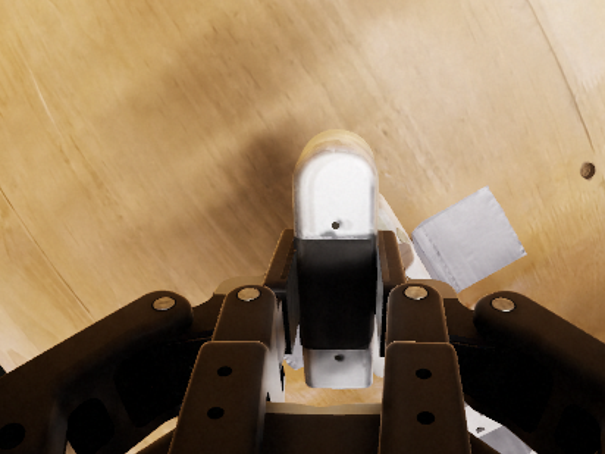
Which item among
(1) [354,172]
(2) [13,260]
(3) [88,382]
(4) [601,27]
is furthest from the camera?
(2) [13,260]

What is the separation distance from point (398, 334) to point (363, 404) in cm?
1.6

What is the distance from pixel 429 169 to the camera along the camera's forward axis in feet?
0.63

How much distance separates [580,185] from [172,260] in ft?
0.73

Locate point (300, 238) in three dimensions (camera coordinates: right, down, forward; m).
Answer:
(-0.001, 0.003, 0.113)

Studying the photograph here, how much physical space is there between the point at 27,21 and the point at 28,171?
0.09 meters

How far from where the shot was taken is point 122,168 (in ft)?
0.69

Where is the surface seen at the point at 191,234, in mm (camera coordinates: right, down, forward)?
(-59, 4, 218)

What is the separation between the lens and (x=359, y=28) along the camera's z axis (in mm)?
171

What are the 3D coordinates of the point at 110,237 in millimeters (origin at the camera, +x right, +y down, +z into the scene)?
(-111, 6, 225)

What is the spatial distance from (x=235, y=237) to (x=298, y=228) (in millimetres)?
108

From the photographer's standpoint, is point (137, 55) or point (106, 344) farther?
point (137, 55)

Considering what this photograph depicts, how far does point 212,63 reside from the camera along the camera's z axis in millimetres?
184

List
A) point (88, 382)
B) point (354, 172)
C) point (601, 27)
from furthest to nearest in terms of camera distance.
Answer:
point (601, 27) → point (354, 172) → point (88, 382)

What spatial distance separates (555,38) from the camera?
0.16 meters

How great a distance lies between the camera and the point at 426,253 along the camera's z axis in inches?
8.12

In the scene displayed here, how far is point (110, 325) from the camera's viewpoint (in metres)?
0.08

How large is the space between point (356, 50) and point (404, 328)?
0.14 m

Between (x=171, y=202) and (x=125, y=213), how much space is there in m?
0.03

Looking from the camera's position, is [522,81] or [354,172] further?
[522,81]

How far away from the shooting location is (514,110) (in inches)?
6.87

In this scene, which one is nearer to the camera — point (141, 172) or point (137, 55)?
point (137, 55)

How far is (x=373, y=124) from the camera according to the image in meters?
0.19
